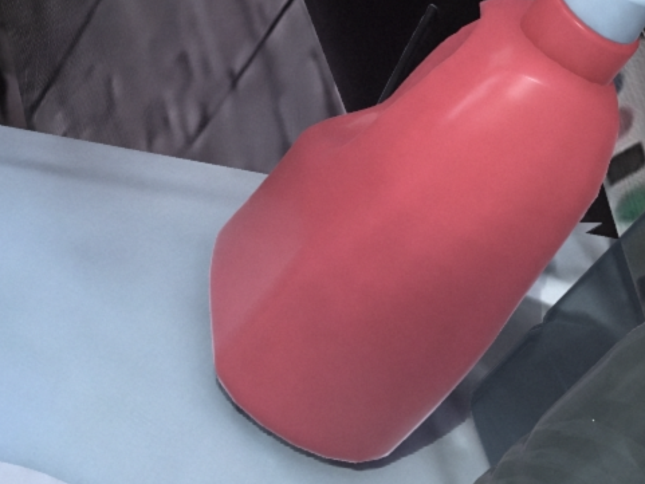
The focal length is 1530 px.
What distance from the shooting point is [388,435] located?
679 millimetres

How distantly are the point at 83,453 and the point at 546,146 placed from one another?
0.746 ft

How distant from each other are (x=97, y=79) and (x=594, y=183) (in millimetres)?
1144

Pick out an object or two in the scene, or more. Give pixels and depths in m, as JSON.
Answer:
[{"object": "red jug", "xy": [460, 184], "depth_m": 0.591}]

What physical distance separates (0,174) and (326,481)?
208 mm

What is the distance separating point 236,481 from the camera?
666 mm

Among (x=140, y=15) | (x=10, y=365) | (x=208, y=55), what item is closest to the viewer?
(x=10, y=365)

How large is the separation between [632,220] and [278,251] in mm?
328

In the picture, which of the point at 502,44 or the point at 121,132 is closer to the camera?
the point at 502,44

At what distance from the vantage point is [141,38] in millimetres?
1602

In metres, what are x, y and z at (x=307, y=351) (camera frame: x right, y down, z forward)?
(-0.006, 0.046, 0.645)

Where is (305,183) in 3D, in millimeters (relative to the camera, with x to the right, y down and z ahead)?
(-7, -25, 658)

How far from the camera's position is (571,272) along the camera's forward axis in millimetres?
907

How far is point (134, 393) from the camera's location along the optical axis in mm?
670

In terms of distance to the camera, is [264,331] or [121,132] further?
[121,132]

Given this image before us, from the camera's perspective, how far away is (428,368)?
2.116ft

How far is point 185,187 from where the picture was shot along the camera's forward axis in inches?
30.64

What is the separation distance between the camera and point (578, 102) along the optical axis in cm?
58.8
